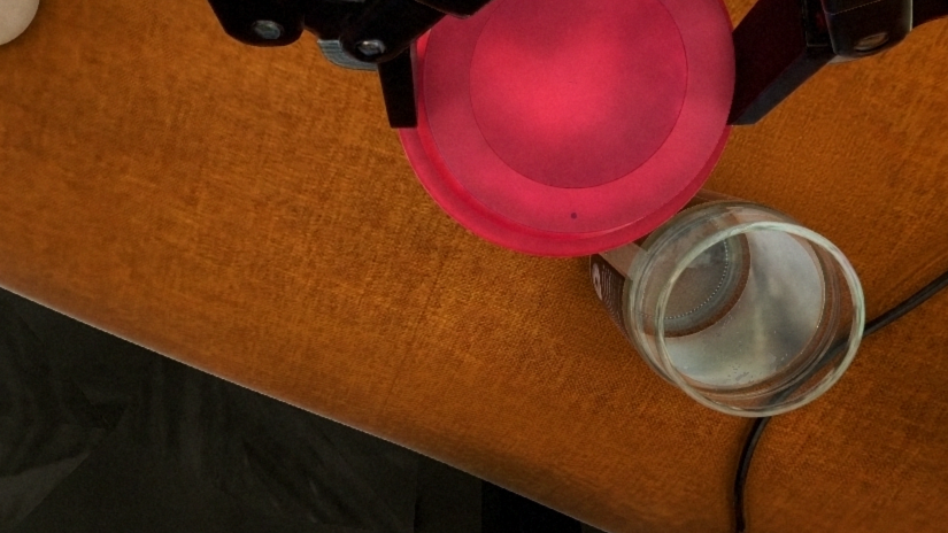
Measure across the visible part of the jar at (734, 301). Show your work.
Actual size ≈ 8.2 cm
Opposite edges: (650, 368), (820, 235)
Size in the image = √((820 − 650)² + (368 − 235)²) = 216 px
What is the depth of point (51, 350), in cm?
87.2
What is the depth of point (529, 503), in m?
0.547
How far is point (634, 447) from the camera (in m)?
0.364
